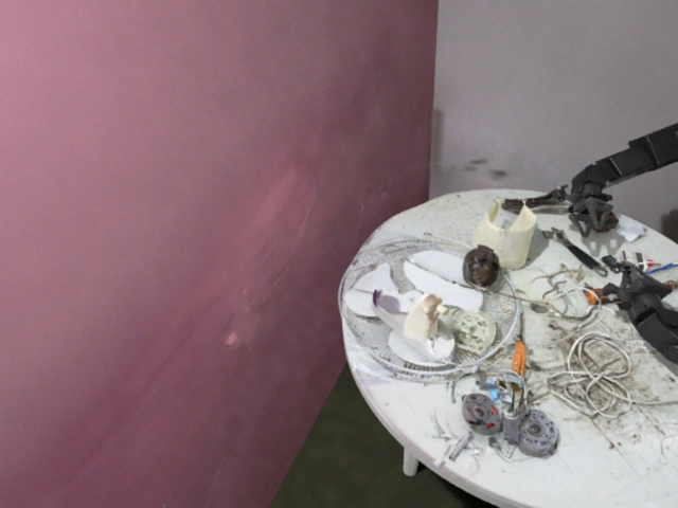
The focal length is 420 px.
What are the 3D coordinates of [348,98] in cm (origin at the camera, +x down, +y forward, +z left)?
(-50.6, 135.4, -2.9)

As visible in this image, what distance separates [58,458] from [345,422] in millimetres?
1253

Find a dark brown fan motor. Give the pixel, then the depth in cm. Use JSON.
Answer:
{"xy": [480, 271], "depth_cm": 115.9}

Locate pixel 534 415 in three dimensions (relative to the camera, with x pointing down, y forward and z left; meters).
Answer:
(0.370, 0.951, -0.448)

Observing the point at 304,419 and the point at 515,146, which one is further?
the point at 515,146

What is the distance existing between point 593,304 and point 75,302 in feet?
4.048

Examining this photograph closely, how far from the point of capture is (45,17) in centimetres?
54.2

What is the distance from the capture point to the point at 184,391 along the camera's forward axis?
3.217ft

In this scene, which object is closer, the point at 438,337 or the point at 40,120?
the point at 40,120

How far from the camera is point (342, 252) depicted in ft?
5.353

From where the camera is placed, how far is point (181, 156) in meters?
0.799

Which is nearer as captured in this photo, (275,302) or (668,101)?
(275,302)

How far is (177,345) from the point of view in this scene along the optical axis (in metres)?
0.919

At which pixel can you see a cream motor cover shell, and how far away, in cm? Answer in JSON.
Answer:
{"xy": [506, 250], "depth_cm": 122.5}

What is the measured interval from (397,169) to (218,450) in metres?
1.403

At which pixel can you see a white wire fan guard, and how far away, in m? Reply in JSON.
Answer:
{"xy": [453, 369], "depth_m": 1.002}

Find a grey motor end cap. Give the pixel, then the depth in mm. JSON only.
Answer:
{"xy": [473, 410], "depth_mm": 956}

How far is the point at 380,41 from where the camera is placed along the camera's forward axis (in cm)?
146.9

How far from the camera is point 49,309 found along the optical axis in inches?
25.27

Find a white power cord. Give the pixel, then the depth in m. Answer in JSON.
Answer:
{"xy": [629, 399], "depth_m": 0.955}

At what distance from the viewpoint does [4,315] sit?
1.926 feet

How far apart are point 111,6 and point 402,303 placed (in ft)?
2.841
